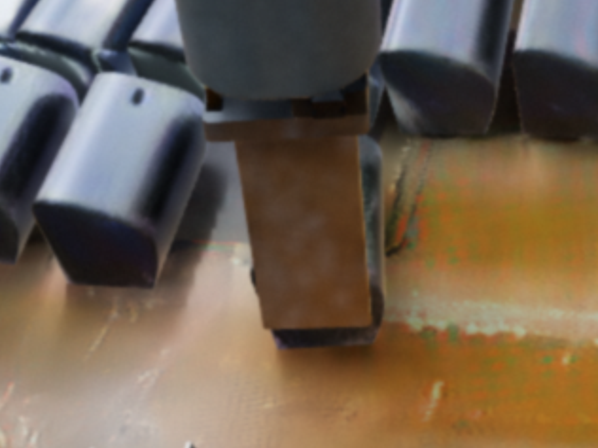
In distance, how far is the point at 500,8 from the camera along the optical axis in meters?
0.54

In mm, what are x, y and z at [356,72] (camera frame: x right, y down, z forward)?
(13, -33, 343)

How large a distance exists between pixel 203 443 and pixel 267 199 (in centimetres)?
8.5

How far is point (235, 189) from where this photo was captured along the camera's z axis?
0.52 m

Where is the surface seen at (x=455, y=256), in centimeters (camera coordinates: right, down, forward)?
(4.8, 1.0, 48.9)

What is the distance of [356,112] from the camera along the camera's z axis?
1.145 feet

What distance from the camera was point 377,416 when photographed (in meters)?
0.45

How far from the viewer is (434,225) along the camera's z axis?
1.637 feet

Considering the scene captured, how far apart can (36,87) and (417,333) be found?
154mm

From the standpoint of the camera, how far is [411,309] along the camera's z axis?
47.4 centimetres

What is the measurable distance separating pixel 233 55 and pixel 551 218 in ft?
0.63

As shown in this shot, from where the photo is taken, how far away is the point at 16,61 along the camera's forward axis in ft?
1.72

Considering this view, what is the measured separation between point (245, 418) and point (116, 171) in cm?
8.9

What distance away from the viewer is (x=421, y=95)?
0.52m

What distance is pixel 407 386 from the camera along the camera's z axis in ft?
1.48

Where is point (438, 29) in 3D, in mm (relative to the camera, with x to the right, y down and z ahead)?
(46, -65, 519)
